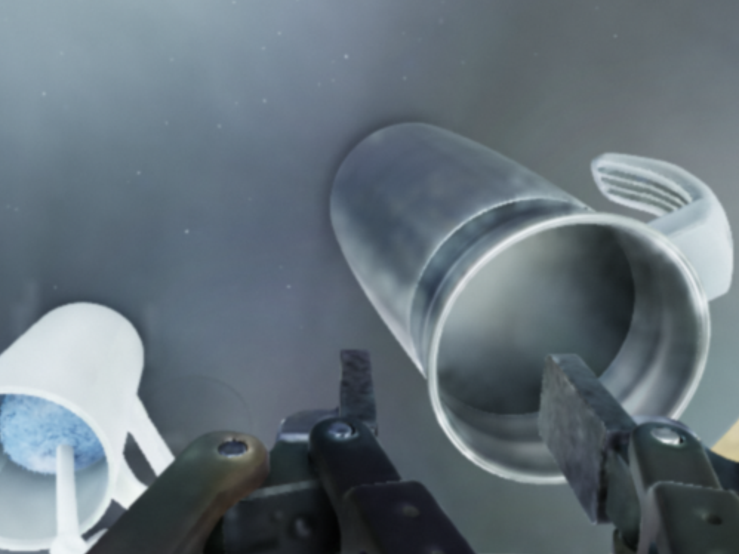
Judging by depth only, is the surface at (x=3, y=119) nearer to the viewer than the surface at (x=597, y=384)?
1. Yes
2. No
2. No
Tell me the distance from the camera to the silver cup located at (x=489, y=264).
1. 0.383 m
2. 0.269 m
1. 0.383 m
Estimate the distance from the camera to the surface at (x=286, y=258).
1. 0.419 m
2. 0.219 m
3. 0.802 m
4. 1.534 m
1. 0.419 m
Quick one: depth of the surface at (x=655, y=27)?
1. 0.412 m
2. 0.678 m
1. 0.412 m
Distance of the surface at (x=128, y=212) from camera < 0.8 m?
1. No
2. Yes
2. Yes
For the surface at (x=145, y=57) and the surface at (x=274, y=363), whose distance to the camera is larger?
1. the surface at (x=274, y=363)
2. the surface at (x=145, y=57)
1. the surface at (x=274, y=363)
